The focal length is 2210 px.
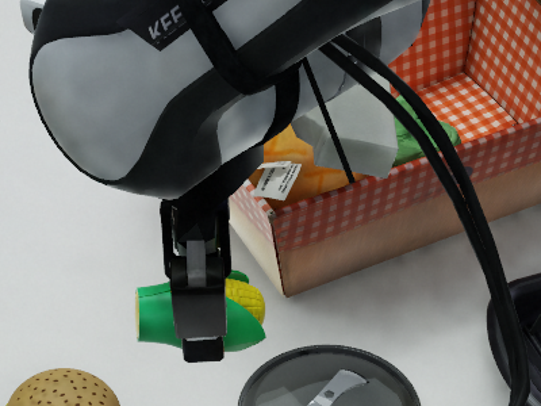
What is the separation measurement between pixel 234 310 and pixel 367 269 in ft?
0.847

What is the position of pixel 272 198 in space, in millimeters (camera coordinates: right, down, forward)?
(1, -3, 1289)

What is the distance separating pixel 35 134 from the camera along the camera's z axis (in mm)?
1520

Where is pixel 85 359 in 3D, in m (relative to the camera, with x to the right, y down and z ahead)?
(-0.114, 0.096, 1.367)

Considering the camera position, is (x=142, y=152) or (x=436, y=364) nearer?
(x=142, y=152)

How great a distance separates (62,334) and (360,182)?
211mm

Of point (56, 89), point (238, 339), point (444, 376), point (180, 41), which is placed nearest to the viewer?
point (180, 41)

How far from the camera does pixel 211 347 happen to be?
3.874ft

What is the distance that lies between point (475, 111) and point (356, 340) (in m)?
0.222

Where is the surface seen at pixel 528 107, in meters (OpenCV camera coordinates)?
(0.174, -0.065, 1.498)

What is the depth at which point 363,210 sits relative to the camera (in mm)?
1360

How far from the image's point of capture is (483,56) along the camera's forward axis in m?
1.535

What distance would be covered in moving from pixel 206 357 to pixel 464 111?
40.3 centimetres

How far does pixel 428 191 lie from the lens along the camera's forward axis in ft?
4.536

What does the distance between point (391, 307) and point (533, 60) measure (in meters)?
0.208

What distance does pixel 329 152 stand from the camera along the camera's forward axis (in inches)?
41.26

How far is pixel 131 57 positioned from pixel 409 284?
578mm

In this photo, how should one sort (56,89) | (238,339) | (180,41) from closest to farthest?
(180,41) → (56,89) → (238,339)

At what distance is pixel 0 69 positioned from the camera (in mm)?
1570

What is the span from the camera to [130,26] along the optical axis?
0.860m

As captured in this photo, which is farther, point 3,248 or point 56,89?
point 3,248

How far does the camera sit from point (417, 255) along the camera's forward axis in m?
1.438
